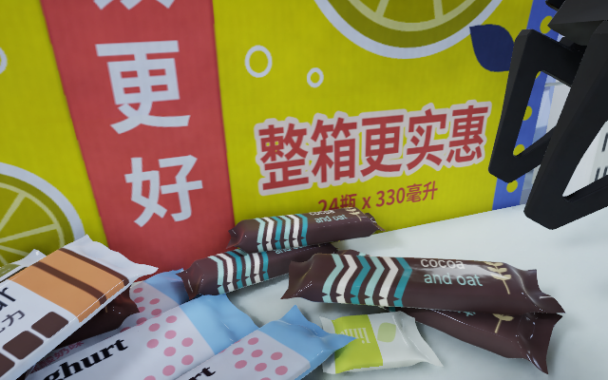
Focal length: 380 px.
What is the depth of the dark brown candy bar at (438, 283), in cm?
21.5
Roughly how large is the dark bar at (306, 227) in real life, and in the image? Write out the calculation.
Actual span ≈ 11.3 cm
Edges: (231, 238), (375, 219)
Span in the image = sqrt((375 - 231)^2 + (238 - 219)^2) = 145 px
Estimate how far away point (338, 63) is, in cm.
26.0
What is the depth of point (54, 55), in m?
0.209
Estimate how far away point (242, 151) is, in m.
0.264
